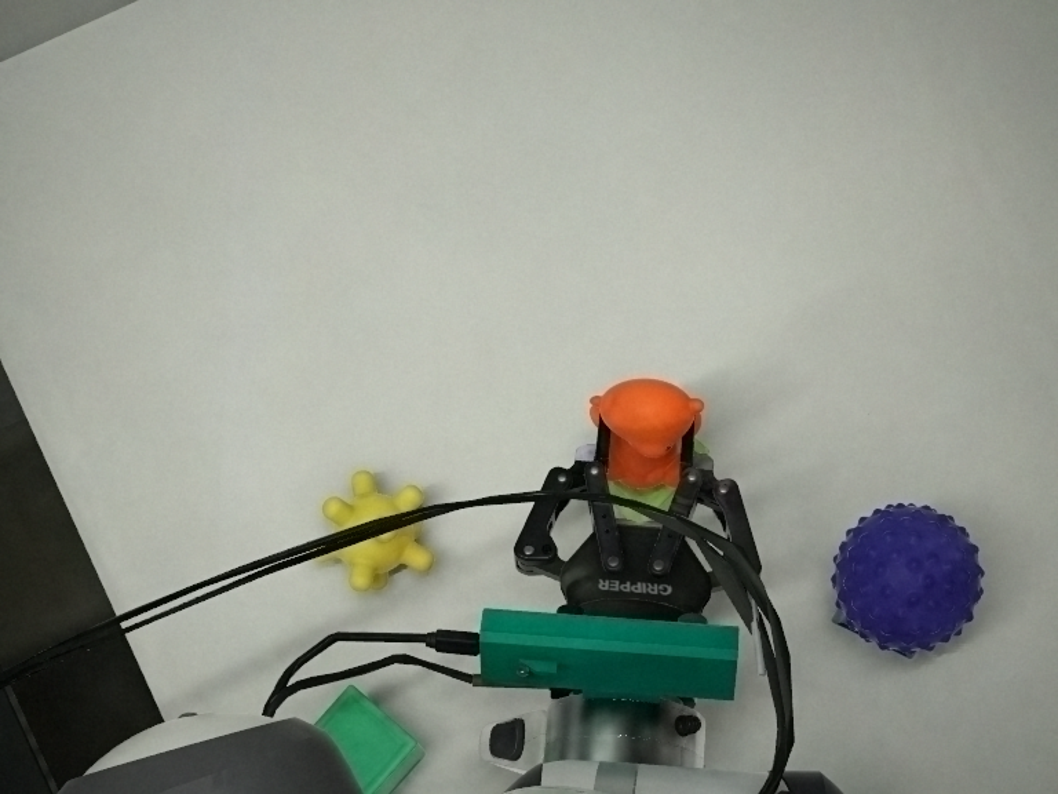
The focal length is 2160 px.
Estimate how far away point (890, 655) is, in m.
1.31
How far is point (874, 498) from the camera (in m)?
1.34
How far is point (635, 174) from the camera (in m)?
1.41
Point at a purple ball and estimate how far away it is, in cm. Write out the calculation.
Position in the image: (880, 590)
Edges: (839, 548), (973, 608)
Span in the image = √((973 - 839)² + (608 - 548)²) = 147 px
True span ≈ 8.2 cm
Distance from the camera = focal length · true span / span in the image = 2160 · 8.2 / 147 = 120.5 cm
